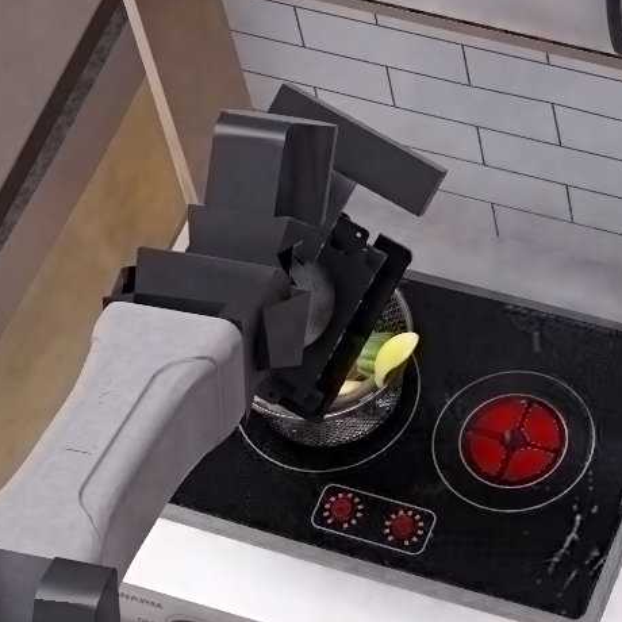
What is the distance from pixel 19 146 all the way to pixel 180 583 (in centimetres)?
32.9

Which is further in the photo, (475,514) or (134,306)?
(475,514)

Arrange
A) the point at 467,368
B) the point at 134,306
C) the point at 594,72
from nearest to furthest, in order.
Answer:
the point at 134,306 → the point at 594,72 → the point at 467,368

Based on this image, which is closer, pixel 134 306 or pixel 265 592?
pixel 134 306

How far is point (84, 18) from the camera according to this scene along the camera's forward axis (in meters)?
2.06

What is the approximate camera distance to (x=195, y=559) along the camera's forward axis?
1839 millimetres

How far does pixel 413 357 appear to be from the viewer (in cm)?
188.5

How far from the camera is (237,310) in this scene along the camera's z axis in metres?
1.46

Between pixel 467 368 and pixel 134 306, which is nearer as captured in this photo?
pixel 134 306

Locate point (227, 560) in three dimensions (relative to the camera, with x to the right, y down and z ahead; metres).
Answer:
(-0.046, 0.138, 1.835)

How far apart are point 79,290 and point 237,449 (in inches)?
5.00

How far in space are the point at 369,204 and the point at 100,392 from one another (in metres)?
0.56

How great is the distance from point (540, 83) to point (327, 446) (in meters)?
0.24

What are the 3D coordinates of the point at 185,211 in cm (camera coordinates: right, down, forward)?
(-7.5, -5.9, 197.2)

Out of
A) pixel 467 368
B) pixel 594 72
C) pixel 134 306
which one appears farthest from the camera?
pixel 467 368

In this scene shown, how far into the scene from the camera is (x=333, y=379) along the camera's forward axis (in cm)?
167.4

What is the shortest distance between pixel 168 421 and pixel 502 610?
0.43m

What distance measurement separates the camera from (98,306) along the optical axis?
1.88m

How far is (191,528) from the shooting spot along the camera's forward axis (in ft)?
6.07

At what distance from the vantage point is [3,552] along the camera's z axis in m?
1.33

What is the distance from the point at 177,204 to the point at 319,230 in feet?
1.15

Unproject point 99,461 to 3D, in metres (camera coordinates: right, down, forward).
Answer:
(-0.088, 0.062, 1.373)

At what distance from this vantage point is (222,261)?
1495mm
